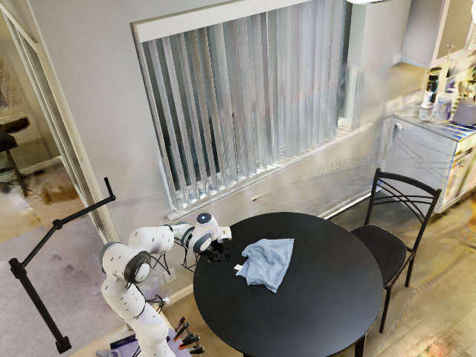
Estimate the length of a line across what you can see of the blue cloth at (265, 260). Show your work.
True size ≈ 30.1 cm
Opposite edges: (241, 253), (288, 267)
Size in the image = √((288 - 241)² + (267 - 253)²) = 49 px
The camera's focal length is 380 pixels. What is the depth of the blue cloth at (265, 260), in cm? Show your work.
Distance from the camera = focal length · true size / size in the image = 380 · 30.1 / 49 = 233.4 cm
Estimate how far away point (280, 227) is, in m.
2.553
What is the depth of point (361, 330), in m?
1.908
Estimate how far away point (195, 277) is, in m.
2.265
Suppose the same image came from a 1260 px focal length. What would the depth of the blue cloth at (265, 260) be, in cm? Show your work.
Distance from the camera = focal length · true size / size in the image = 1260 · 30.1 / 49 = 774.0 cm
